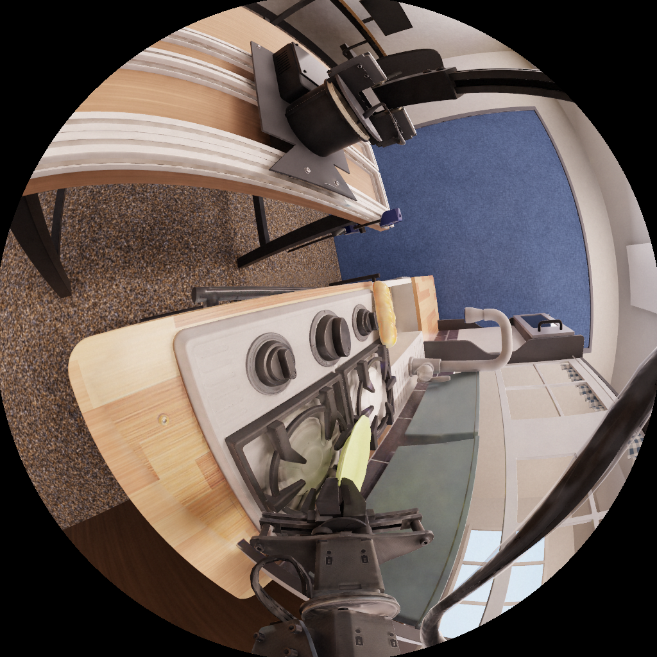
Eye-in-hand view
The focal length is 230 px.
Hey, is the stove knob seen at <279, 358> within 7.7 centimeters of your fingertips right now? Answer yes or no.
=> no
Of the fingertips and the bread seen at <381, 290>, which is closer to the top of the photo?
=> the bread seen at <381, 290>
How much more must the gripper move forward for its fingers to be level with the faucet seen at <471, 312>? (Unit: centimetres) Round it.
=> 27 centimeters
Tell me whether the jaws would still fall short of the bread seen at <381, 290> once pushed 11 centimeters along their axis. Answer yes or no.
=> yes
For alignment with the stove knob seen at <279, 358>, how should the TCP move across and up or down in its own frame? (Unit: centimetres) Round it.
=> left by 4 centimeters and up by 10 centimeters
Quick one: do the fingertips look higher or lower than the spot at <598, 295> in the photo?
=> lower
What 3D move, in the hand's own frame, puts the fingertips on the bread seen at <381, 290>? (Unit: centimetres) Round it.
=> right by 7 centimeters, up by 19 centimeters and forward by 17 centimeters
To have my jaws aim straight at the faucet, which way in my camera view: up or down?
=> up
